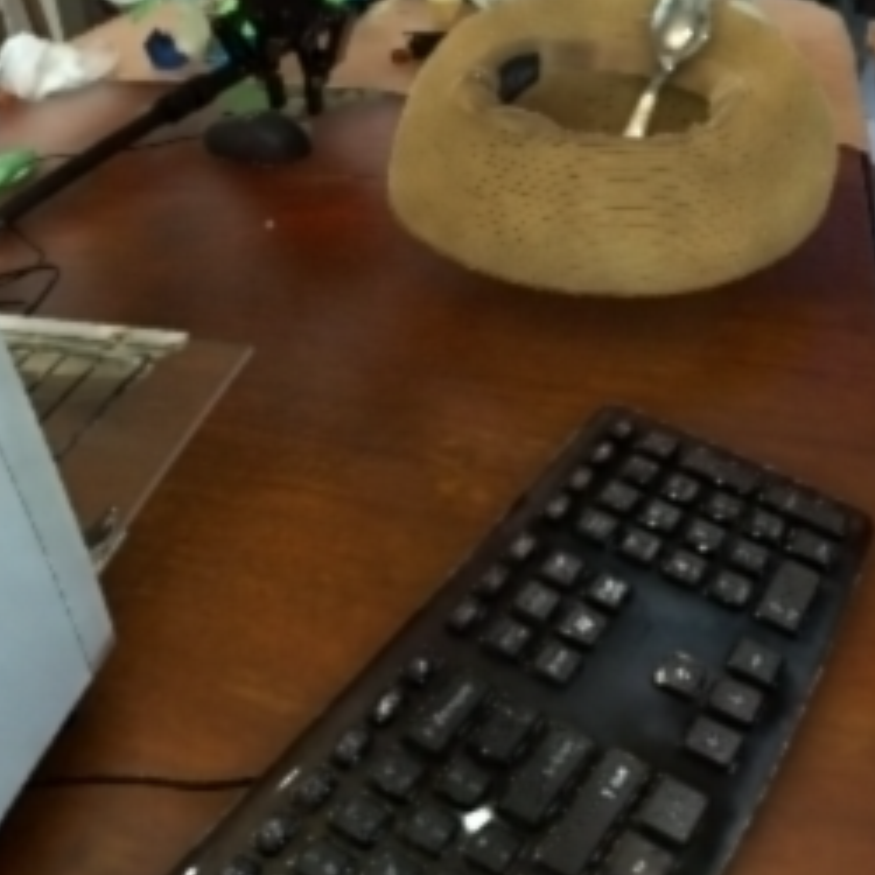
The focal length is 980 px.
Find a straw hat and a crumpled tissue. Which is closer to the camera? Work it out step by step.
Straw hat: pixel (722, 145), depth ≈ 51.2 cm
Crumpled tissue: pixel (26, 75), depth ≈ 96.6 cm
Depths: 51.2 < 96.6
Answer: straw hat
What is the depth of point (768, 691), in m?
0.317
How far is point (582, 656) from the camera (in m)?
0.323
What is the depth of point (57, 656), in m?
0.292
